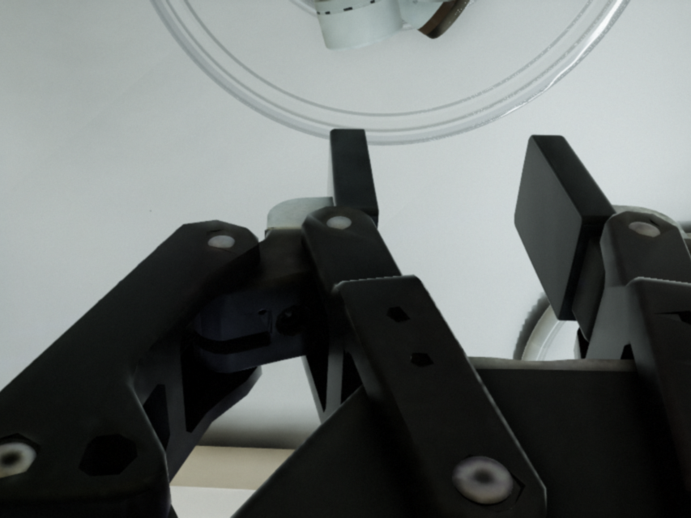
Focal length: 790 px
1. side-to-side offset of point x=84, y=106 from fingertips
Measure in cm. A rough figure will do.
My estimate is 10 cm left.
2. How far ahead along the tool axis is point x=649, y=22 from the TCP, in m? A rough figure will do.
Estimated 0.09 m.
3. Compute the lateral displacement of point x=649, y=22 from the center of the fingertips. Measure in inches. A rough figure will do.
Just about 3 in right.
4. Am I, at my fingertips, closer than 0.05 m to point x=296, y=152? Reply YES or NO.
NO.
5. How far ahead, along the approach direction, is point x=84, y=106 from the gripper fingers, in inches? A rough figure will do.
About 4 in along the axis.
